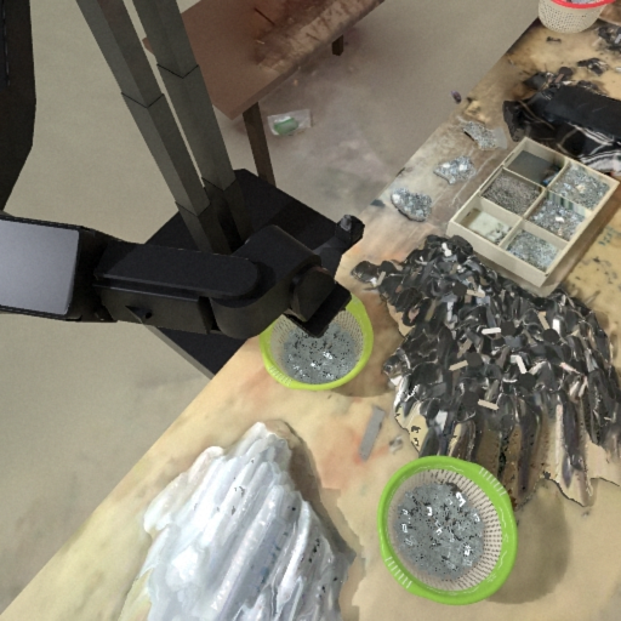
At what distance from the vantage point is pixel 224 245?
138.8 cm

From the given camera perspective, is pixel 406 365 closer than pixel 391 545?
No

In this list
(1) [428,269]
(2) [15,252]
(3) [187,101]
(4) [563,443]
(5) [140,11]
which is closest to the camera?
(2) [15,252]

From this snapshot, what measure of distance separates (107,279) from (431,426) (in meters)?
0.45

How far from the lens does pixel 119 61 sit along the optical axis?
86.8 centimetres

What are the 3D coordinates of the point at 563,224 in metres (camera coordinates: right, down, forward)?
(0.406, -0.137, 0.819)

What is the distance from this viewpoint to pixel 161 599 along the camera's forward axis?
0.62 meters

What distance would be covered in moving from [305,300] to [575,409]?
0.40 m

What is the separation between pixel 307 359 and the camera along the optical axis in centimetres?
75.5

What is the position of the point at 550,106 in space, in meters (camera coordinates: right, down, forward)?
(0.427, -0.364, 0.909)

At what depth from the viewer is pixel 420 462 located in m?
0.62

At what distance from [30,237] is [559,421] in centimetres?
63.2

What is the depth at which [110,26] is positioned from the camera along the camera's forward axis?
0.80m

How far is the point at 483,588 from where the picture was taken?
55.7cm

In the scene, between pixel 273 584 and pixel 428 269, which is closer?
pixel 273 584

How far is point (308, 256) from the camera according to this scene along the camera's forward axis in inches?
19.11

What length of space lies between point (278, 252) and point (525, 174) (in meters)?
0.58
